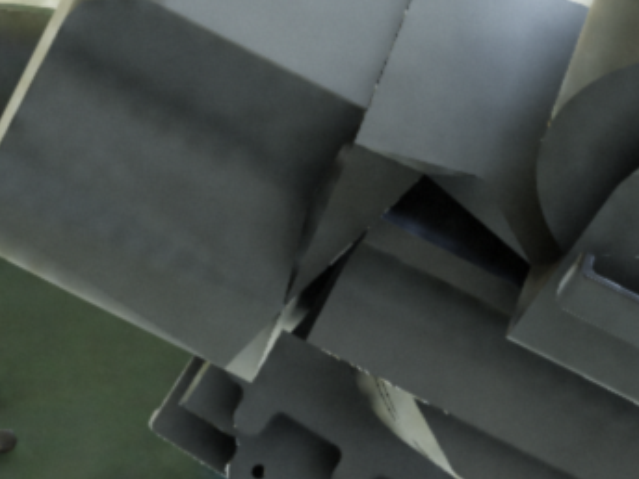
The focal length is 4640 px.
**What's the range from the camera to pixel (340, 296)?
(A) 0.68 meters (B) 1.47 meters**
(A)

**So how far away from us is pixel (255, 181) in this picture?
(A) 1.31 meters (B) 0.35 meters (C) 0.18 meters (D) 0.68 meters**
(D)

**how far away is pixel (212, 21) from the camera in this shot
(A) 1.05 meters (B) 0.66 meters (C) 0.42 meters (D) 0.26 meters**
(B)

**Estimate depth: pixel (547, 452).
(A) 0.36 meters (B) 2.43 meters (C) 1.29 meters (D) 0.68 meters**
(D)

**For this image, determine the depth of pixel (51, 216).
(A) 0.68 meters (B) 1.34 meters**
(A)

**Along the viewing direction, how far away is pixel (86, 164)?
(A) 0.68 meters (B) 3.18 meters (C) 6.90 meters (D) 1.47 meters**
(A)

